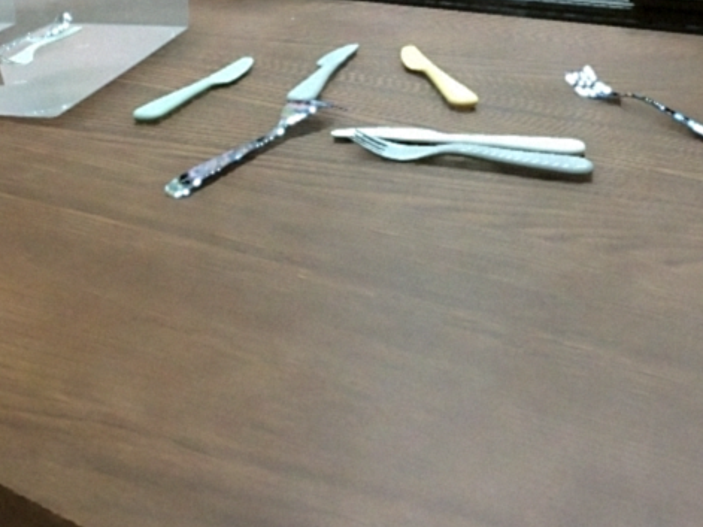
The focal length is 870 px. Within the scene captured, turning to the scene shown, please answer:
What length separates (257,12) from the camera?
96.8cm

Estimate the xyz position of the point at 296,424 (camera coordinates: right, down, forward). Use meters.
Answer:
(-0.022, 0.063, 0.342)

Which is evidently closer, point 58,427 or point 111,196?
point 58,427

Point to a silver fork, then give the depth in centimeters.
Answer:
(687,123), 61.1 centimeters

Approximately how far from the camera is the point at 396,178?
21.78 inches

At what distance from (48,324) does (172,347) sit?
65 millimetres

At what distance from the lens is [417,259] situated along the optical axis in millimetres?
459

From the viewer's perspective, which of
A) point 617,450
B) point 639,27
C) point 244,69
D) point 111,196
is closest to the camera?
point 617,450

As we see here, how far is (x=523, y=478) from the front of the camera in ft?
1.030

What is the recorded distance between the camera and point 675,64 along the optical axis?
762 mm

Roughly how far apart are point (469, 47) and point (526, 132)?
232 millimetres

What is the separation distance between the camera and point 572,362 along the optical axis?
376 millimetres

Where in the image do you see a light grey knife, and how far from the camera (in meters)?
(309, 84), 0.699 meters

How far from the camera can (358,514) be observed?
11.79 inches

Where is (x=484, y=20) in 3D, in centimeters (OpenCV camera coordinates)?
(14.0, -25.6, 91.8)

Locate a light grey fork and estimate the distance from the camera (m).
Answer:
(485, 156), 0.558 m

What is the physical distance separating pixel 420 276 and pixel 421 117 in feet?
0.795

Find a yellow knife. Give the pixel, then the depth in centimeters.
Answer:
[458,97], 66.4 centimeters

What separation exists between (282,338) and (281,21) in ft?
2.001

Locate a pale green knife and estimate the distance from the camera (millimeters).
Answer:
(172,103), 669 millimeters

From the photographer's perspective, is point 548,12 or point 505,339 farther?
point 548,12

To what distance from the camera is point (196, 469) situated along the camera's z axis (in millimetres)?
320
